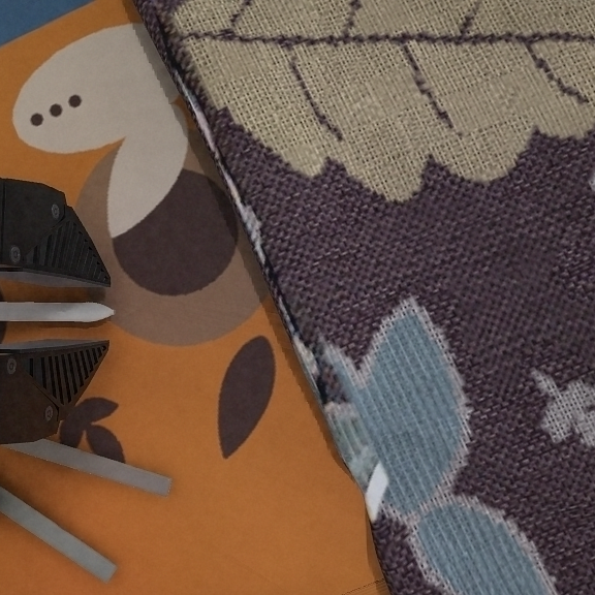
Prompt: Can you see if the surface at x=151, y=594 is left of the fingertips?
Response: no

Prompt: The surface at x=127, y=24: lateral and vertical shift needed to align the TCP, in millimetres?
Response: 14 millimetres to the right, then 135 millimetres up

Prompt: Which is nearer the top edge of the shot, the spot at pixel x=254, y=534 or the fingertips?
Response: the fingertips

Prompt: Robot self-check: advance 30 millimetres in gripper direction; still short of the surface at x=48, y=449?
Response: no

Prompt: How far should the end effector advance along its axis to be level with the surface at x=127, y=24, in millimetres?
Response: 14 millimetres

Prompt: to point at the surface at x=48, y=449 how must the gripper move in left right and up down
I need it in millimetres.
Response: 18 millimetres to the left, then 61 millimetres down

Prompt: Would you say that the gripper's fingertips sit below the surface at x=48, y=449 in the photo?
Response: no

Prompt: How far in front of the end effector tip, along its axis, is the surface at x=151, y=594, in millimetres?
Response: 15 millimetres

